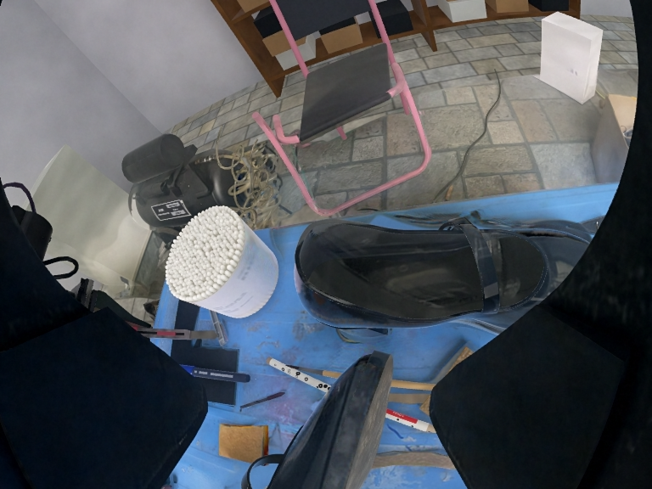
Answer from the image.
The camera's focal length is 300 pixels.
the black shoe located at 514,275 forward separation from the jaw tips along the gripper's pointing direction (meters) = 0.129
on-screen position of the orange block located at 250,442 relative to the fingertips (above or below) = below
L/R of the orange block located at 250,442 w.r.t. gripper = left
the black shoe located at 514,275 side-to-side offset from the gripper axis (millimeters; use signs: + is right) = +157
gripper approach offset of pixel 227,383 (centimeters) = 18.7
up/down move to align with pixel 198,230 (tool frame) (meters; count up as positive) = +0.042
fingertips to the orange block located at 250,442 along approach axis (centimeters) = 13.9
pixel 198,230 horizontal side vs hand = left
